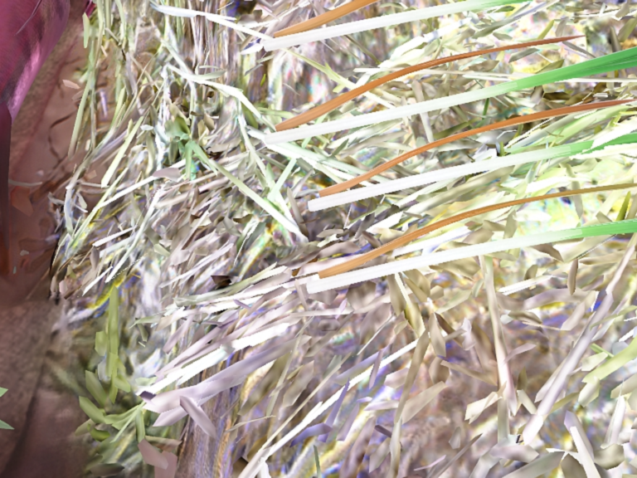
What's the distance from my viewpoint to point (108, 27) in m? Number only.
0.651
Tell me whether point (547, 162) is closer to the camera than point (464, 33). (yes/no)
yes
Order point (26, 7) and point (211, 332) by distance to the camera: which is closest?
point (211, 332)
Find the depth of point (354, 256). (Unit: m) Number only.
0.409
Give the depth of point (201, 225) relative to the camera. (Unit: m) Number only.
0.503
